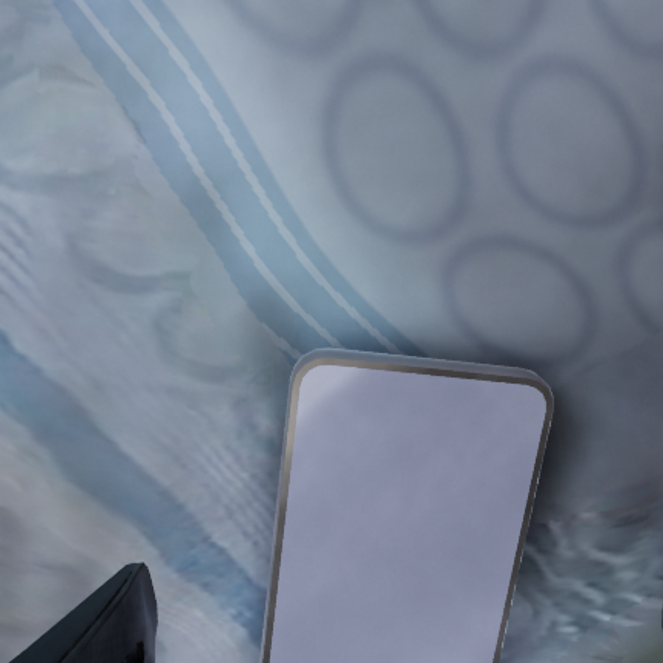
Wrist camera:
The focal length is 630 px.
1. 3.2 centimetres forward along the gripper axis — would that still leave it short of the phone? (Y/N)
Y.
2. lateral/vertical alignment correction for the spot at [240, 0]
(in cm)
3.8 centimetres left and 9.2 centimetres up.
3. gripper pushed 4.5 centimetres where it points... still short of the spot at [240, 0]? (Y/N)
Y.
4. Is the gripper lined up with the phone to within 5 centimetres? (Y/N)
Y.
